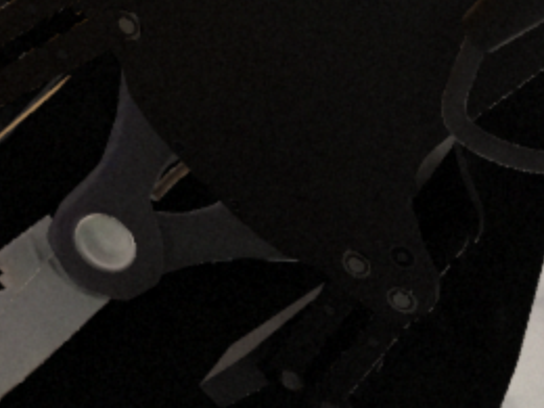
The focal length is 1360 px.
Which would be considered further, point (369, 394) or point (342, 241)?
point (369, 394)

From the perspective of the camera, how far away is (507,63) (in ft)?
0.691

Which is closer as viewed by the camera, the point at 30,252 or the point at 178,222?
the point at 30,252

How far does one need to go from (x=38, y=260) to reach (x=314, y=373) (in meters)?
0.082

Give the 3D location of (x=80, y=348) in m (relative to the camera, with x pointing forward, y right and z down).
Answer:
(0.327, -0.046, 0.035)

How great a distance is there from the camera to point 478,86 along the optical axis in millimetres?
215

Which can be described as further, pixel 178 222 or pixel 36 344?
pixel 178 222

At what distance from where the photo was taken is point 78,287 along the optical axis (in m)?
0.327

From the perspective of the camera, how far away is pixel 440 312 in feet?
1.399

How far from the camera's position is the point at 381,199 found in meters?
0.238

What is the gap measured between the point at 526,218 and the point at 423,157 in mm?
257

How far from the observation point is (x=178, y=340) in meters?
0.340

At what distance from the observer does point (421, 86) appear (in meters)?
0.220

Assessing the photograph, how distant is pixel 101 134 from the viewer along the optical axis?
14.38 inches

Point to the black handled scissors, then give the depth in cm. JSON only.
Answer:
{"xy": [80, 262], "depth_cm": 32.7}

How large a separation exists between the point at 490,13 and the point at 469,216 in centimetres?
10.1

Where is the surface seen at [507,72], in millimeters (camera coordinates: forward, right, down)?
(211, 36, -20)

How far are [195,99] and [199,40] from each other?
13mm
